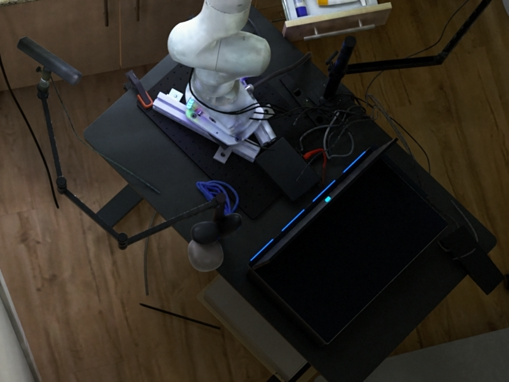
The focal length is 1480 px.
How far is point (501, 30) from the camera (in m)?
4.966
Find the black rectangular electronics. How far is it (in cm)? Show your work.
Position in the image: (356, 230)
Opposite edges: (286, 305), (408, 185)
Size in the image = √((408 − 286)² + (305 − 185)²) = 171 px
Real size ≈ 45.6 cm
Depth = focal length × real size ÷ size in the image = 1480 × 45.6 ÷ 171 = 394.7 cm
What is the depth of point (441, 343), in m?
4.655
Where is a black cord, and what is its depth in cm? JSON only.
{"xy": [37, 144], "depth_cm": 454.4}
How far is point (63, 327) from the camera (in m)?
4.573
